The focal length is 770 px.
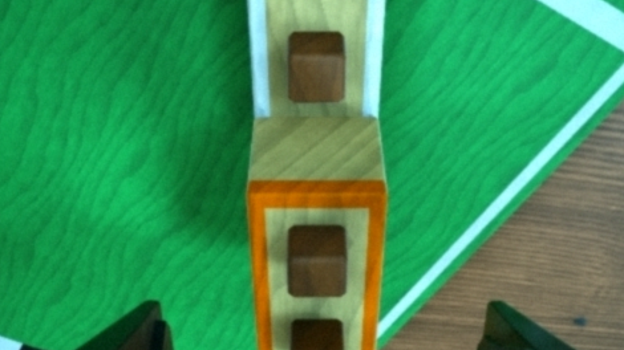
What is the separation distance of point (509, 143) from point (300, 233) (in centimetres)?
7.9

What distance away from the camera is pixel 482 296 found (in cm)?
26.6

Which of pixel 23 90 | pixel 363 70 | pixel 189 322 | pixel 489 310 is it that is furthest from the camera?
pixel 189 322

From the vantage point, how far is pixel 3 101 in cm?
21.1

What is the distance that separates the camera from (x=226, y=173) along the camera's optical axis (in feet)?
0.743

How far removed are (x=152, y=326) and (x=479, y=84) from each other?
0.371 feet

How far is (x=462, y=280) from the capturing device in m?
0.261

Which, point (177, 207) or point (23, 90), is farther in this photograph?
point (177, 207)

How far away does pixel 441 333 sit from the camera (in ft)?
0.911

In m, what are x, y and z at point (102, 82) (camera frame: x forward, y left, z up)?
(0.208, 0.056, 0.025)

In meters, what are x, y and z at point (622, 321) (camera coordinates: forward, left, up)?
(0.274, -0.111, -0.052)

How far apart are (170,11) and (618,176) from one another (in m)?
0.140

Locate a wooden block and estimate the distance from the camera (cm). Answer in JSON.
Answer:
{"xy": [328, 224], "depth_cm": 17.5}

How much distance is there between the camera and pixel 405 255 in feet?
0.811

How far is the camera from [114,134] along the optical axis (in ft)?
0.715

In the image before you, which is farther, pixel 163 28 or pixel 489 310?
pixel 163 28

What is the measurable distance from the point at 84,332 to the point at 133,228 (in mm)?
55

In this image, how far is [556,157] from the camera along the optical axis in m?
0.223
